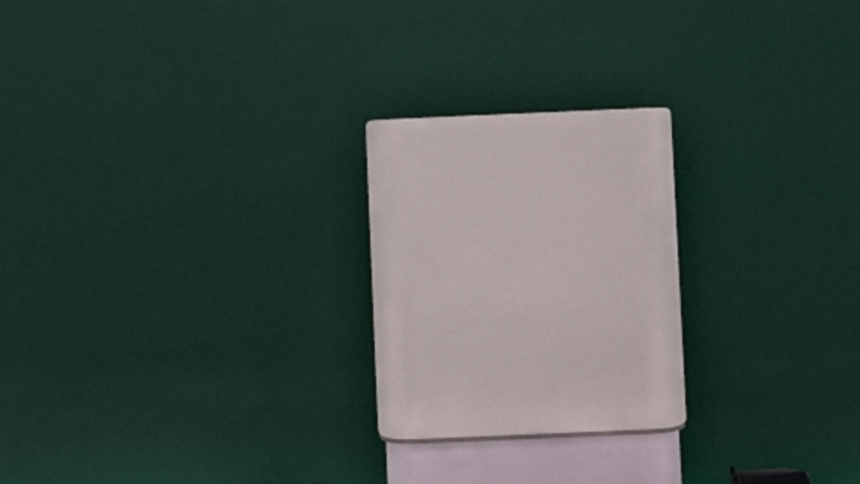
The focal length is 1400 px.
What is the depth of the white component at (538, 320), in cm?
17.9
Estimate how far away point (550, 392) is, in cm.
17.8
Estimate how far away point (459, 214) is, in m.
0.179
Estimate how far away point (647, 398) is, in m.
0.178
